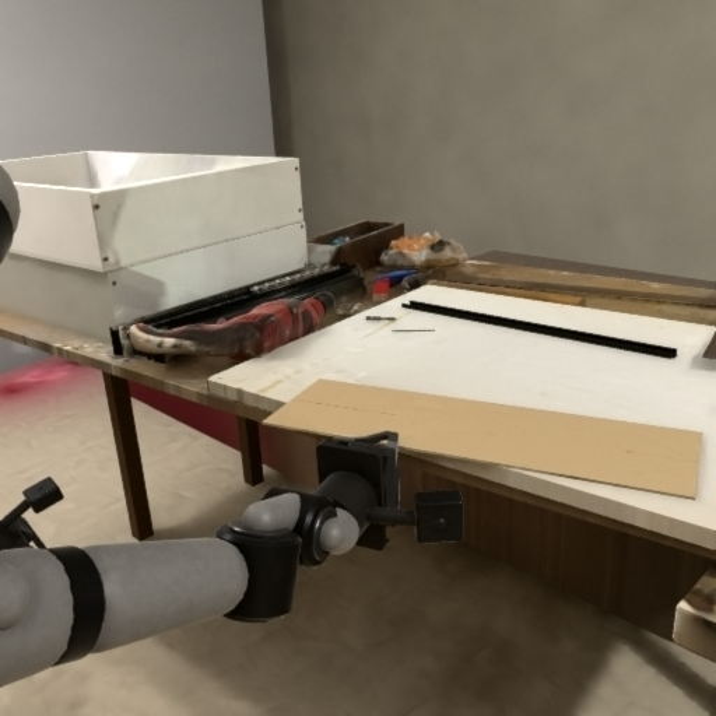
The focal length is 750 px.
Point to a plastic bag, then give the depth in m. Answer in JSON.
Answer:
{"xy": [421, 251], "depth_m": 1.559}

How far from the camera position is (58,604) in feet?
1.275

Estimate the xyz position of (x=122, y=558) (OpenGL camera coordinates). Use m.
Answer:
(-0.138, -0.118, -0.439)

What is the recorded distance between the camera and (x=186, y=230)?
126.4cm

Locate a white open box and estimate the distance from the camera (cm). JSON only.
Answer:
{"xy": [123, 202], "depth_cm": 116.1}

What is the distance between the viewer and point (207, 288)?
1322mm

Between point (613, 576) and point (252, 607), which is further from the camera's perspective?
point (613, 576)

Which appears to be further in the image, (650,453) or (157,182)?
(157,182)

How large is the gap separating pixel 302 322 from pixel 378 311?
0.156 meters

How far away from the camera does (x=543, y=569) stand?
5.938 ft

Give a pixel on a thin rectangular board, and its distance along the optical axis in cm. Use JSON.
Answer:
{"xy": [355, 410], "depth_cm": 86.9}

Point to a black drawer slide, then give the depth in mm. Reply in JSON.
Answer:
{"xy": [530, 326], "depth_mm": 1126}

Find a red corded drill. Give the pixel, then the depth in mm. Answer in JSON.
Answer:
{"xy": [266, 336], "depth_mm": 1062}

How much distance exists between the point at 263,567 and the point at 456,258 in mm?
1104

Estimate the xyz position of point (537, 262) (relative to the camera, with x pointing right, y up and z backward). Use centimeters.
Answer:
(57.8, 30.8, -240.3)

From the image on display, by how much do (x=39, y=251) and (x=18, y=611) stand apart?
3.372ft

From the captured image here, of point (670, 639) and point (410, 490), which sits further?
point (410, 490)

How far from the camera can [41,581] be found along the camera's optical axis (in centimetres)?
38.7

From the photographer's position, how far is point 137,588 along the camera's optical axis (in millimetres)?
434

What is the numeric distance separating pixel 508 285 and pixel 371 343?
42.8 centimetres

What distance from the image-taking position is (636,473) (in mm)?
705

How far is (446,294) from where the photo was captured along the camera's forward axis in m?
1.318
